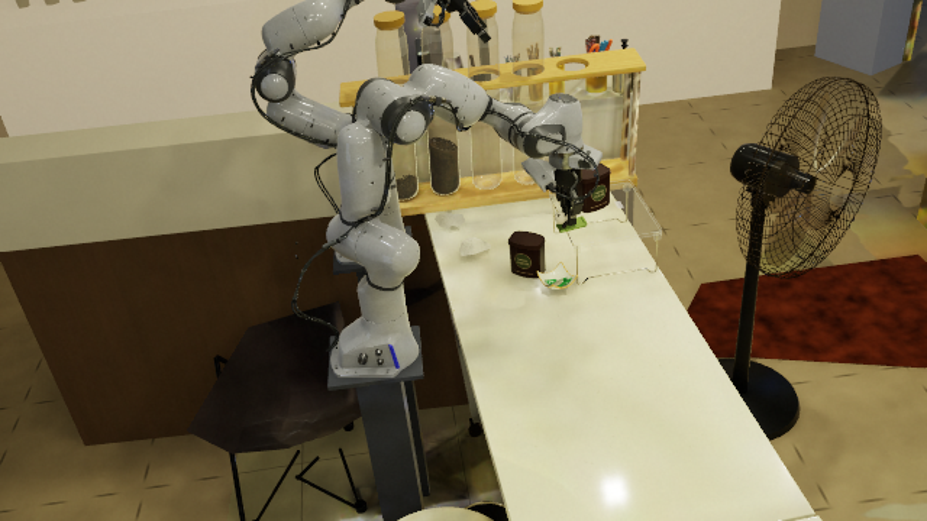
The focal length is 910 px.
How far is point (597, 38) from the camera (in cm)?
295.0
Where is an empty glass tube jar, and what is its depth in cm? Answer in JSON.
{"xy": [533, 48], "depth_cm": 267.1}
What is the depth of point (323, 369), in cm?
324.5
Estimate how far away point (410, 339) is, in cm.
227.0
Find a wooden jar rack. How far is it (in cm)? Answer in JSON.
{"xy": [636, 65], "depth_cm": 270.4}
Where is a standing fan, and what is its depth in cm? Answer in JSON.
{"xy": [778, 188], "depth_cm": 270.9}
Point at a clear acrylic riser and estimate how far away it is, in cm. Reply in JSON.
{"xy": [603, 226], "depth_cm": 249.7}
